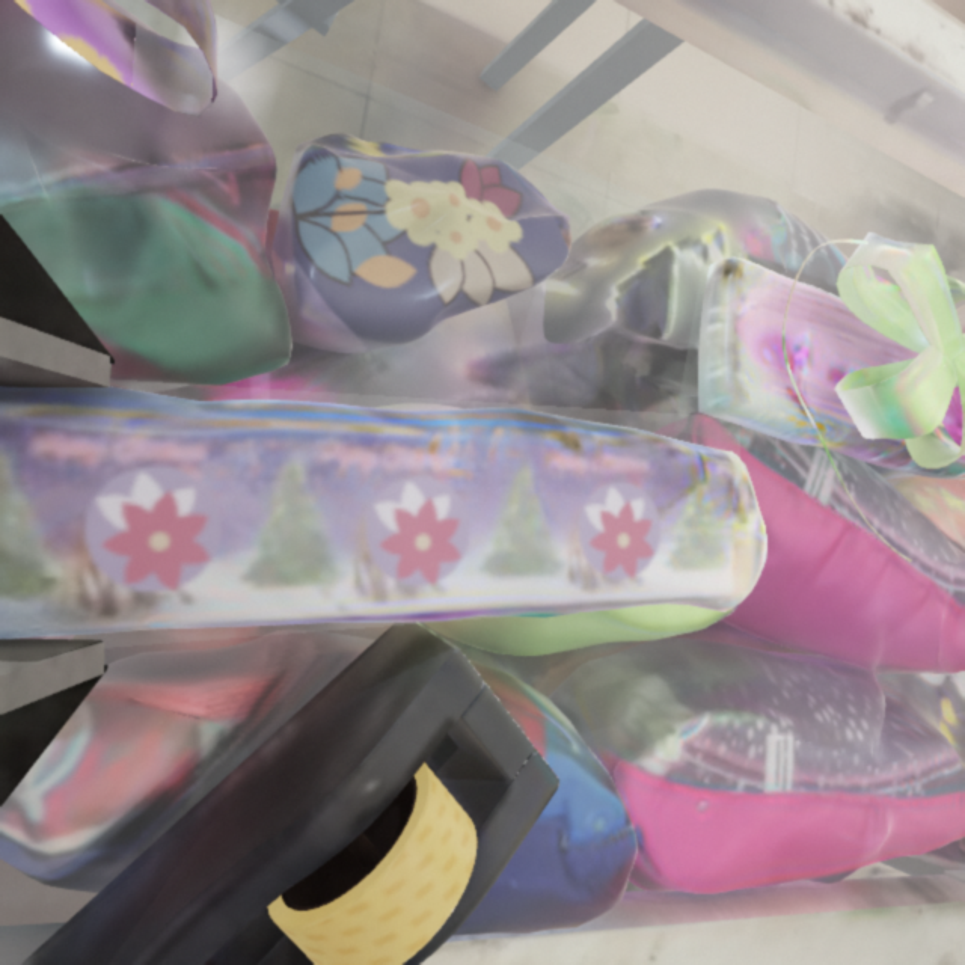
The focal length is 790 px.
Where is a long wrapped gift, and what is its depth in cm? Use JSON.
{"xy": [312, 489], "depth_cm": 17.3}
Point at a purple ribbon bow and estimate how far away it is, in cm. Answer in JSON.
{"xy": [97, 41], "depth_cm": 21.2}
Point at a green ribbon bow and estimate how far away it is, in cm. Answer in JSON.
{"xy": [931, 315], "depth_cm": 28.4}
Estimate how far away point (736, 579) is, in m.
0.228
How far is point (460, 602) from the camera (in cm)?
19.2
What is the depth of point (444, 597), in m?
0.189
